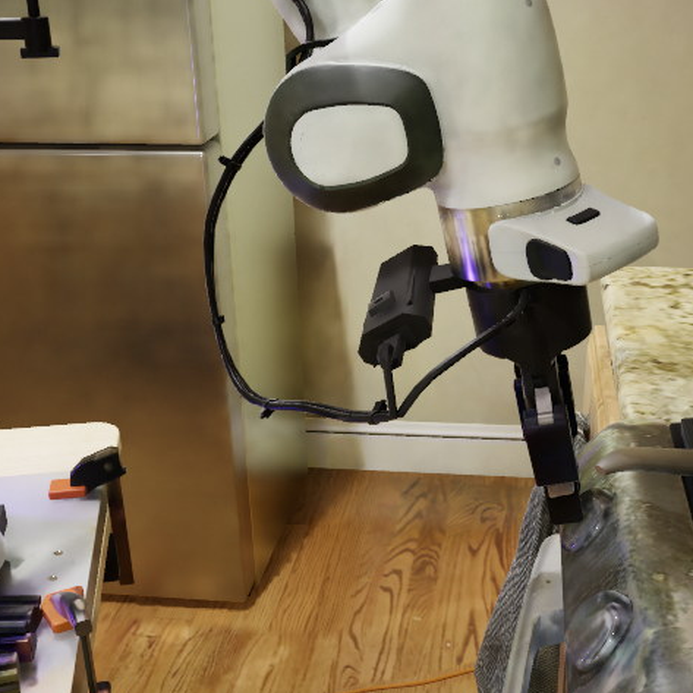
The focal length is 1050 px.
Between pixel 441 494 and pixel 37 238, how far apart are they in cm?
122.6

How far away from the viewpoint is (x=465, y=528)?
2473mm

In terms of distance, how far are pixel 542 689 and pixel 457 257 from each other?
684mm

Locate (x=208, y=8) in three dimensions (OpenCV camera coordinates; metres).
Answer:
(-0.230, -0.568, 1.793)

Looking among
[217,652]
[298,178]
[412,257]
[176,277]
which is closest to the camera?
[298,178]

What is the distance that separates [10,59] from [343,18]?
1.25 metres

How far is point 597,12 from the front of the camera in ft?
7.49

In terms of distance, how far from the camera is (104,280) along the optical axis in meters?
1.92

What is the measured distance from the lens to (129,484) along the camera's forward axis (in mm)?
2086

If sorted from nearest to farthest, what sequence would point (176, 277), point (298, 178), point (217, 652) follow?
point (298, 178) → point (176, 277) → point (217, 652)

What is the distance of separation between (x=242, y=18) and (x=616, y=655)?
167.6cm

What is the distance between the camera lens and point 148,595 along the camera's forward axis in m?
2.19

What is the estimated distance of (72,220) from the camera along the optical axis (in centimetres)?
188.7

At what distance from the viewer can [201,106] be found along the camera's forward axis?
1.77 metres

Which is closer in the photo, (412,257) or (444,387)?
(412,257)

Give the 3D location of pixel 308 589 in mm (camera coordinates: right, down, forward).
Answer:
(-82, 523, 2241)

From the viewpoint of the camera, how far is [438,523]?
2.50 meters

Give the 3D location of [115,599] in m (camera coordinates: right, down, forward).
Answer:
(-0.491, 0.538, 2.227)

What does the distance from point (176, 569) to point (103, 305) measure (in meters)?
0.58

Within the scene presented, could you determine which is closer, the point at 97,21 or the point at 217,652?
the point at 97,21

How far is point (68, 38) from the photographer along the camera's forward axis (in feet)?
5.78

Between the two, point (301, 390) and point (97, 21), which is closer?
point (97, 21)

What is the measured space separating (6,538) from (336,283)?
1754 mm
